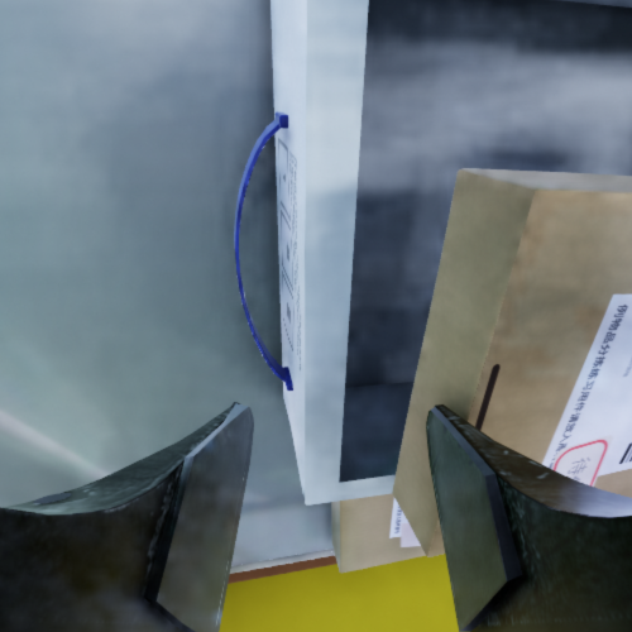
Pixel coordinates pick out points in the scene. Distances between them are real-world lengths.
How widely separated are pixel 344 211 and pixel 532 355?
0.235 feet

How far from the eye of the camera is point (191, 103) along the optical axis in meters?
0.209

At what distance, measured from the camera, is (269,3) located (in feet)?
0.655

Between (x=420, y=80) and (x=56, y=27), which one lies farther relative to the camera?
(x=420, y=80)

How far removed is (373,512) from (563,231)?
0.828ft

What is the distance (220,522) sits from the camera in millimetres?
111

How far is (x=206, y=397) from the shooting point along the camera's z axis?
0.273 metres

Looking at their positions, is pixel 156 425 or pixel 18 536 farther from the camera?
pixel 156 425

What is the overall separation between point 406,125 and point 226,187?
8.9 cm

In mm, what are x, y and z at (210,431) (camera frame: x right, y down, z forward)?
(-27, 31, 115)

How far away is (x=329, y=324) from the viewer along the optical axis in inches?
6.41

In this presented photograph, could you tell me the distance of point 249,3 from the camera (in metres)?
0.198

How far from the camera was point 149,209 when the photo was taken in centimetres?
22.3

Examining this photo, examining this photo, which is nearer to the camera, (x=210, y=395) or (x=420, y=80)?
(x=420, y=80)

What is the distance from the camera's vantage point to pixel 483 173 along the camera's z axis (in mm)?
123

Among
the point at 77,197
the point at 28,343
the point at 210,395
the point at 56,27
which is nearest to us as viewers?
the point at 56,27

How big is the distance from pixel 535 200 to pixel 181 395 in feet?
0.731

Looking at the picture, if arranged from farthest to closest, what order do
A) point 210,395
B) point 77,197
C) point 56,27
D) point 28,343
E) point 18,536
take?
point 210,395 → point 28,343 → point 77,197 → point 56,27 → point 18,536

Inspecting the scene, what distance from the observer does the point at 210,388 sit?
271mm

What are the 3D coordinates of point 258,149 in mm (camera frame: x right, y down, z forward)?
(-20, -59, 175)

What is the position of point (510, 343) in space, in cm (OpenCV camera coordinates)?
(5.3, 0.8, 12.0)

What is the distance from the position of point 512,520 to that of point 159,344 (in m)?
0.216

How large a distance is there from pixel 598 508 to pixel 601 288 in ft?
0.263
